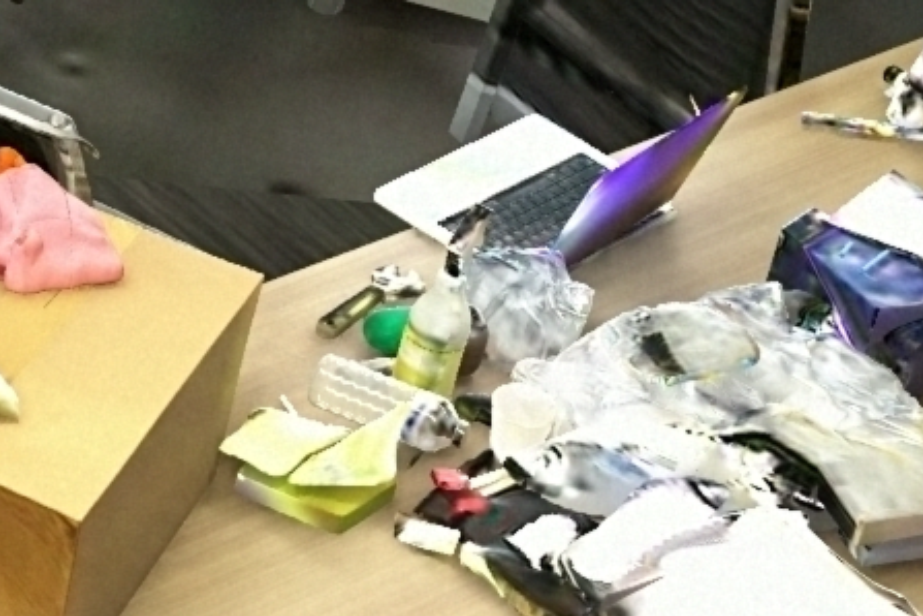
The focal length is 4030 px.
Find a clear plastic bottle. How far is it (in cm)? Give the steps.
Position in the image: (374, 399)
Opposite edges: (311, 375), (454, 432)
Apparent size = √((454 − 311)² + (432 − 375)²) = 154 px
True size ≈ 16.4 cm
Distance from the camera = focal length × true size / apparent size = 4030 × 16.4 / 154 = 429.2 cm
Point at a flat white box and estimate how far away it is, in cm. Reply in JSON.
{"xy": [890, 497], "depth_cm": 425.9}
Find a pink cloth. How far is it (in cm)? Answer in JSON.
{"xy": [27, 211], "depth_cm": 395.1}
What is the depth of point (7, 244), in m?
3.936
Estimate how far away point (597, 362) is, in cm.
431.8
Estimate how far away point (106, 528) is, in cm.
379.8
